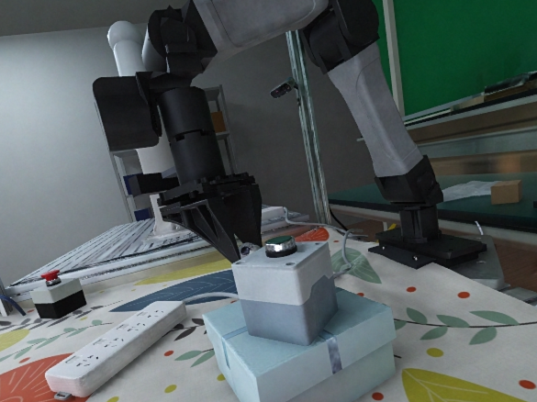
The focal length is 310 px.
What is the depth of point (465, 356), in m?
0.317
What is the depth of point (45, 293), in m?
0.668
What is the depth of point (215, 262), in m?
0.882
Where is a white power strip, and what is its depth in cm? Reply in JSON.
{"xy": [143, 327], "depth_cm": 47.2}
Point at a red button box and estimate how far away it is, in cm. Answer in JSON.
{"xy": [55, 307], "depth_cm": 67.2}
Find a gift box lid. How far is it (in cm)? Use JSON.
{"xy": [256, 368], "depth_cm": 24.6}
